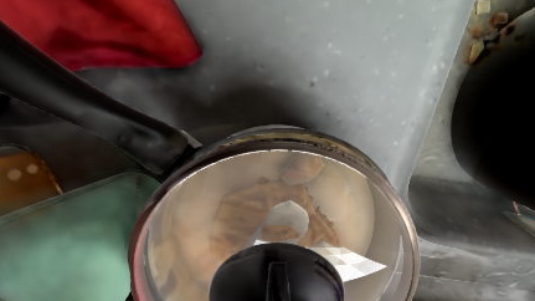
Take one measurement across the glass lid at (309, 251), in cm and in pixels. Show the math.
Actual size ~ 16.5 cm
Opposite edges: (128, 251), (419, 251)
Size in pixels = 419 - 128 = 291 px
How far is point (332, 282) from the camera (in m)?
0.12
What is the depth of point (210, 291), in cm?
12.4
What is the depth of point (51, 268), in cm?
9.6
